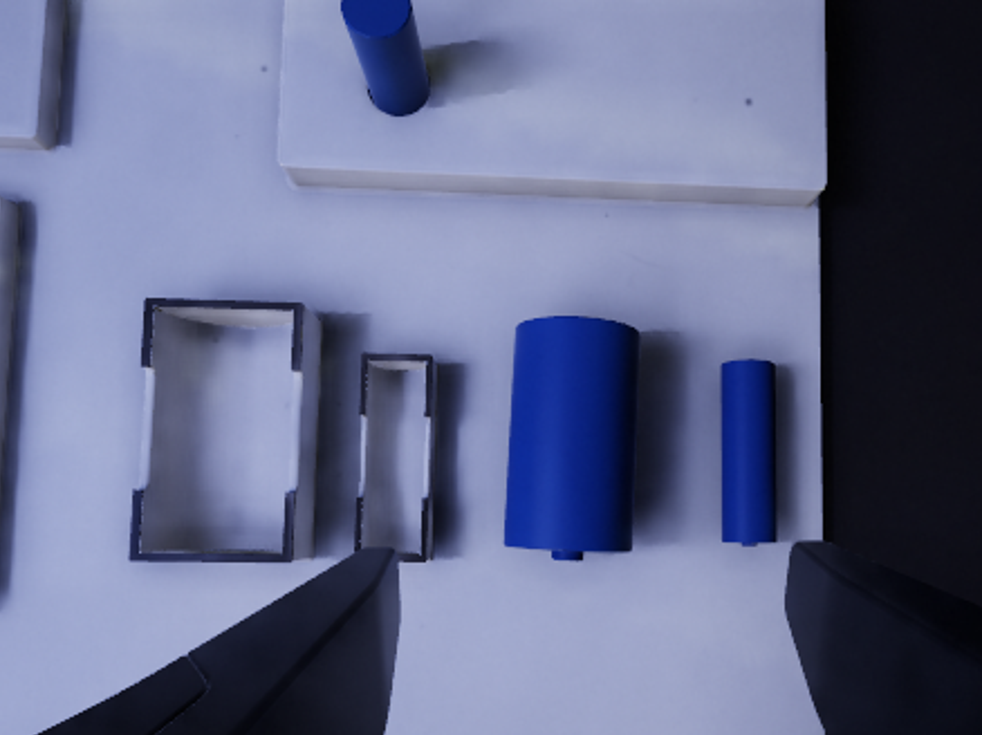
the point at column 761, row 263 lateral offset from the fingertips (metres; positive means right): 0.061
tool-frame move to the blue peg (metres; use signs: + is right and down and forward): -0.037, -0.065, 0.145
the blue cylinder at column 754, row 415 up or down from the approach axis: down
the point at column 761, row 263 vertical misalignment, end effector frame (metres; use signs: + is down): -0.019
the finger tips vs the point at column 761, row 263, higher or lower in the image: lower
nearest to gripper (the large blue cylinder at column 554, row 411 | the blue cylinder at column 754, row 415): large blue cylinder
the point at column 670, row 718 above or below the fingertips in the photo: below
